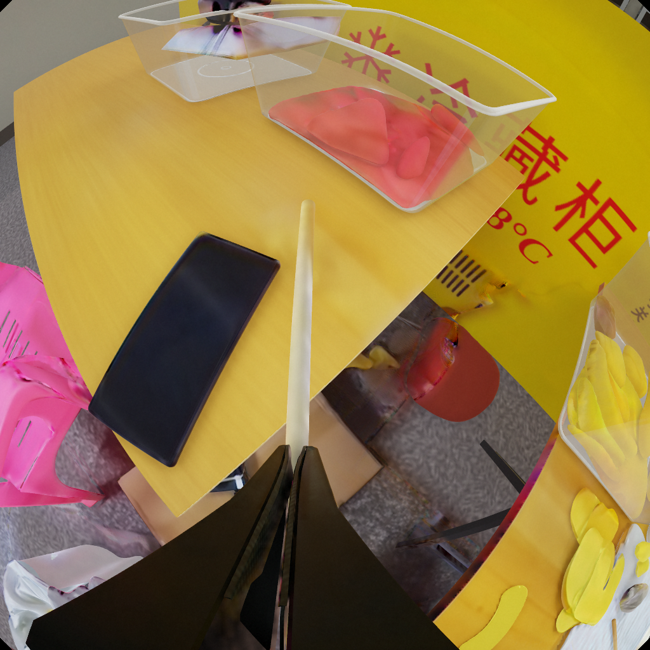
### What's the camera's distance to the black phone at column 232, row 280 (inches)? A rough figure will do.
8 inches

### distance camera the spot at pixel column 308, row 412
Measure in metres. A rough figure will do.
0.10 metres

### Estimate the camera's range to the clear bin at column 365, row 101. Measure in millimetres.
203 millimetres

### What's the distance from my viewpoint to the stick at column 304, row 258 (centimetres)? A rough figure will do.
13 centimetres

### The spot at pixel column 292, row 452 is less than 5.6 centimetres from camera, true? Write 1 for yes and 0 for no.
0

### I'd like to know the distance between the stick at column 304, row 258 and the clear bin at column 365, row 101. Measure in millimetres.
173 millimetres

